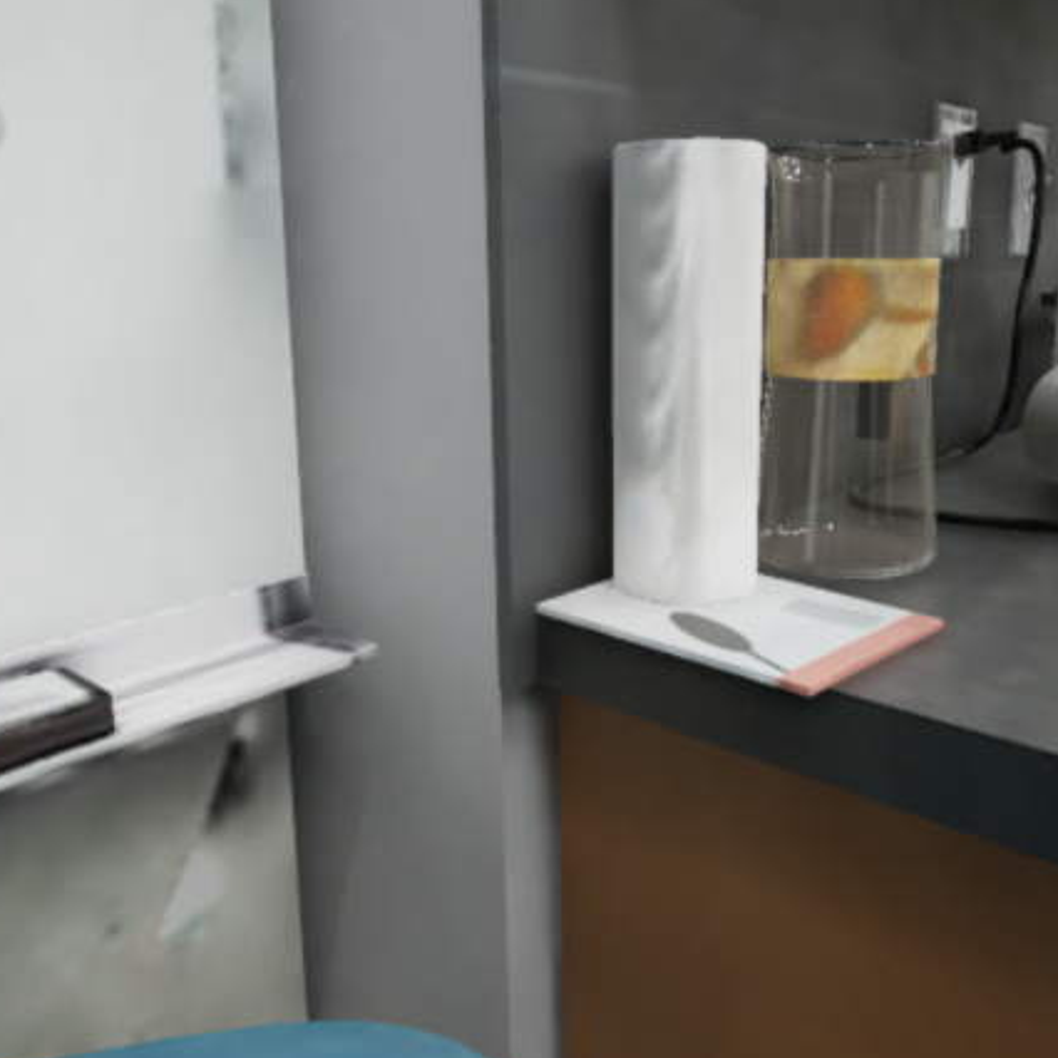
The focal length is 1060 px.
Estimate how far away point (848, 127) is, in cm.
67.0
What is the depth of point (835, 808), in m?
0.42
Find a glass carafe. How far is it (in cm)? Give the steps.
Position in the image: (855, 321)
Opposite edges: (847, 578), (858, 142)
Span in pixels = √((858 − 847)² + (578 − 142)²) = 436 px
Physical span ≈ 20.9 cm
Depth = focal length × physical span ÷ span in pixels = 1060 × 20.9 ÷ 436 = 50.8 cm
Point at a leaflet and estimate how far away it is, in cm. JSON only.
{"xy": [813, 629], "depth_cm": 44.7}
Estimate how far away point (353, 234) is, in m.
0.52
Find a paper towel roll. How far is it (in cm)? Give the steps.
Position in the image: (679, 545)
Opposite edges: (689, 139), (689, 605)
Span in pixels = 605 − 139 = 466 px
Physical span ≈ 20.3 cm
Depth = focal length × physical span ÷ span in pixels = 1060 × 20.3 ÷ 466 = 46.2 cm
